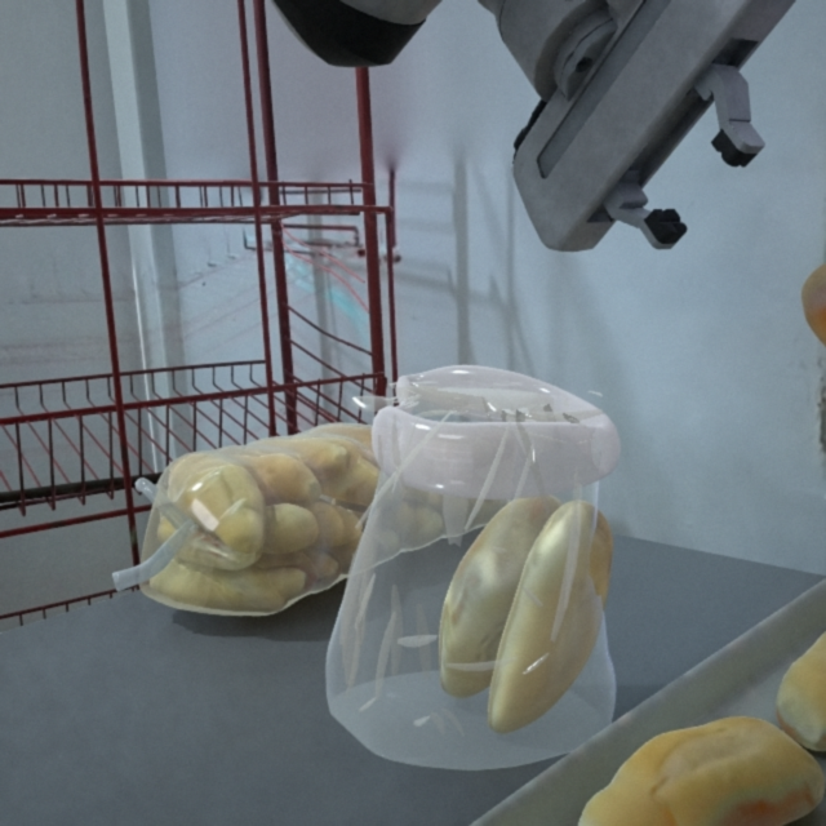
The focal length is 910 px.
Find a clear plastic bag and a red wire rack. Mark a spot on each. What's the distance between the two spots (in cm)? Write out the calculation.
Clear plastic bag: at (489, 554), depth ≈ 50.0 cm
Red wire rack: at (363, 102), depth ≈ 108.5 cm
Gap in the image plane ≈ 45.7 cm
Depth gap = 108.5 − 50.0 = 58.5 cm
Total distance = √(gap in the image plane² + depth gap²) = √(45.7² + 58.5²) = 74.2 cm
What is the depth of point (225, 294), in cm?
157.0
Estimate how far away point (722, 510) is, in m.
0.963
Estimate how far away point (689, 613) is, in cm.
73.0
